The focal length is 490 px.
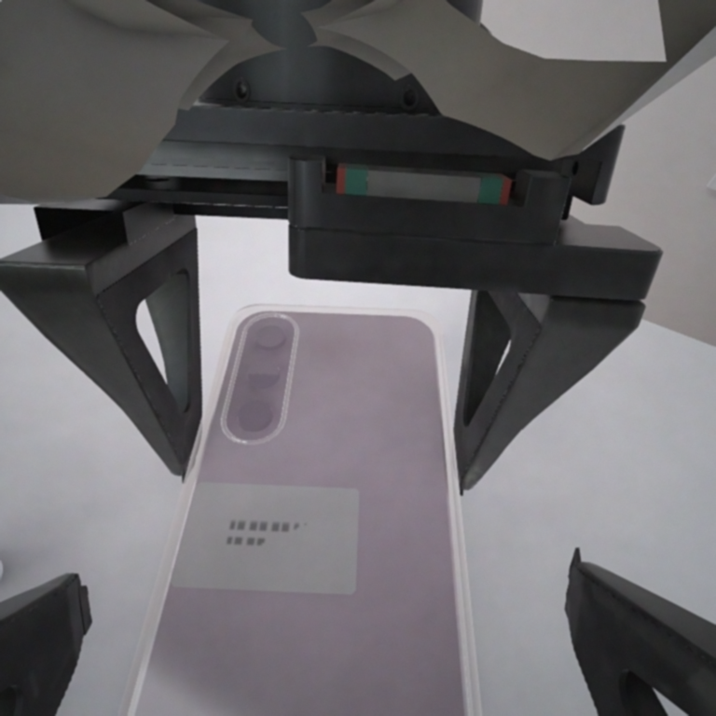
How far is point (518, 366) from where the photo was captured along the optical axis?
10.6 cm

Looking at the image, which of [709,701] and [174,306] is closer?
[709,701]

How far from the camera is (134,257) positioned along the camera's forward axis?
0.363 ft

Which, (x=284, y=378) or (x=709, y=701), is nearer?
(x=709, y=701)

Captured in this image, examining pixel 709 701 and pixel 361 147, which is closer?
pixel 709 701

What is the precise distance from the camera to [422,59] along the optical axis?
16mm

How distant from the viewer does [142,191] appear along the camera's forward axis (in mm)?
105

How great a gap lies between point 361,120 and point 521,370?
6.0cm

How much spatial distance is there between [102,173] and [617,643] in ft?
0.308

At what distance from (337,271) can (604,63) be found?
74 mm

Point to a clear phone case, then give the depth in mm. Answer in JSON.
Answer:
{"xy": [254, 561], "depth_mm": 122}

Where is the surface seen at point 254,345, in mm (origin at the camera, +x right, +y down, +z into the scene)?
(-35, -4, 170)

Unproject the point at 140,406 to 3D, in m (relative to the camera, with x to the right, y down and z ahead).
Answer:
(-0.053, 0.012, 0.120)

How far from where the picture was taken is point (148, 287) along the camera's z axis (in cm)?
11.7

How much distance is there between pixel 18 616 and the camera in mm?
75

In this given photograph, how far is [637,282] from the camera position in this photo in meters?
0.089

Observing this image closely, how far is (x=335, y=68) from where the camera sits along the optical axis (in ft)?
0.259
